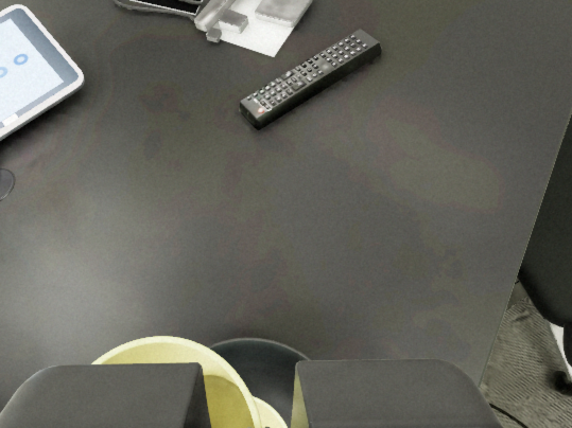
In this photo, of the remote control @ column 275, row 106 and the small adapter @ column 229, row 17, the one closer to the camera is the remote control.
Looking through the camera, the flat grey box @ column 279, row 7 is about 0.617 m away.
Relative to the camera, the spot at column 457, row 204 sits at a depth of 0.459 m.
In the depth comparison of the spot at column 188, row 119 and the spot at column 96, row 344, the closer one is the spot at column 96, row 344.
From the lens, the spot at column 447, row 250 is about 0.436 m away.
In the depth comparison of the spot at column 313, row 174 and the spot at column 241, row 402, the closer one is the spot at column 241, row 402.
